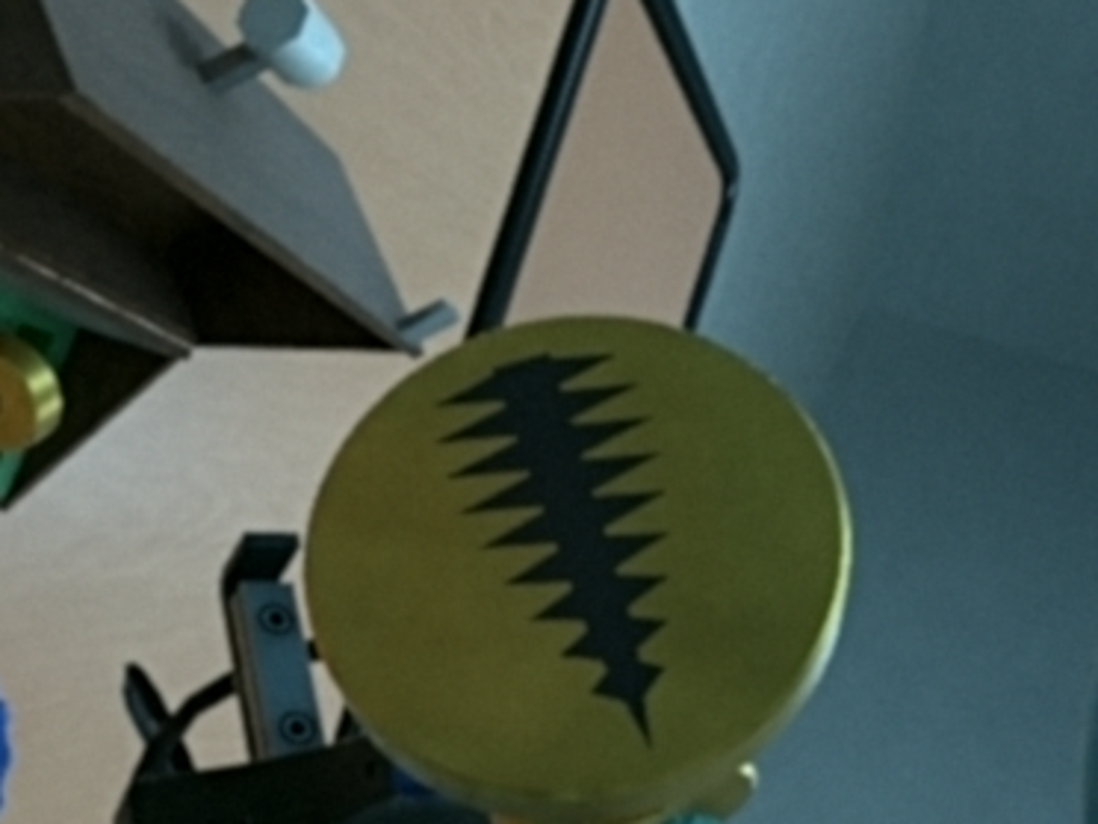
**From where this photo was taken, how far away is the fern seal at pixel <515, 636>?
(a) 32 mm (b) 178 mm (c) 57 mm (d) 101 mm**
d

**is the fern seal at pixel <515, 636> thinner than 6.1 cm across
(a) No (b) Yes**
b

